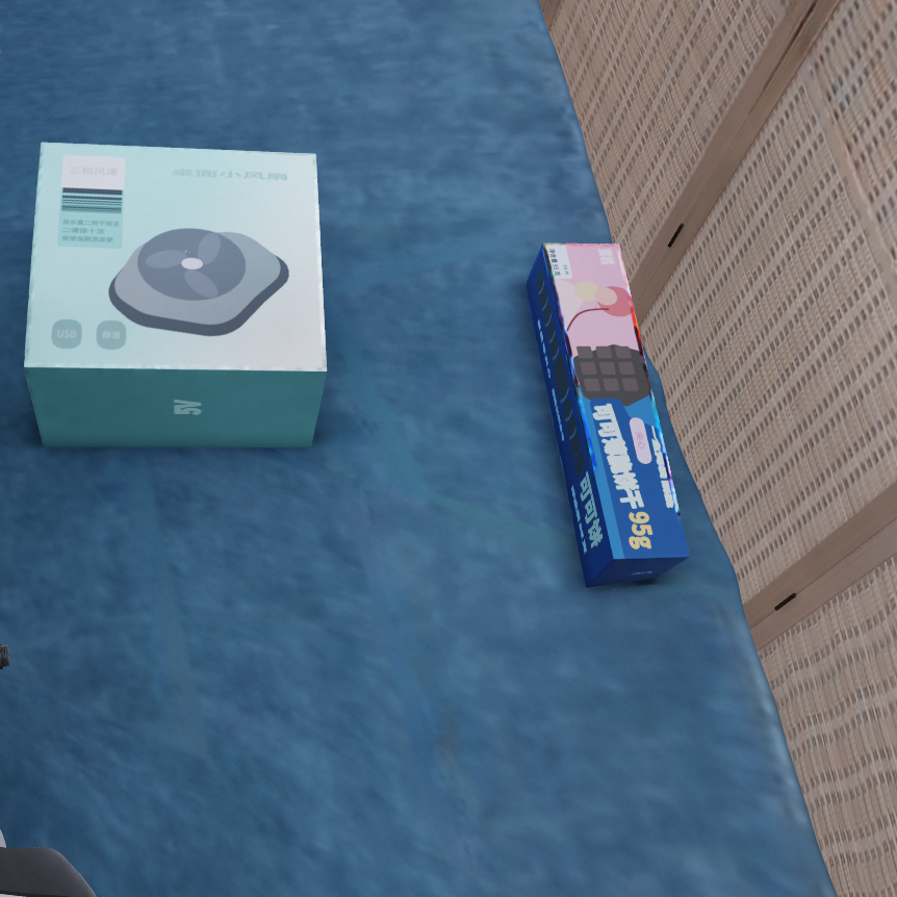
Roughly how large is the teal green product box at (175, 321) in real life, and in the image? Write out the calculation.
Actual span: about 18.3 cm
Edges: (175, 147), (175, 447)
Apparent span = 447 - 147 = 300 px
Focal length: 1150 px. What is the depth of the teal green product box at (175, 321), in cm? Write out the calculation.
Distance = focal length * actual span / apparent span = 1150 * 18.3 / 300 = 70.2 cm
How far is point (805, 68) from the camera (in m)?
1.197
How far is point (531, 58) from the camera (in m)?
0.911
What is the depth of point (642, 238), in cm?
160.6
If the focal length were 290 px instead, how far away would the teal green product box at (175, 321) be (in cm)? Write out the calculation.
Distance = focal length * actual span / apparent span = 290 * 18.3 / 300 = 17.7 cm
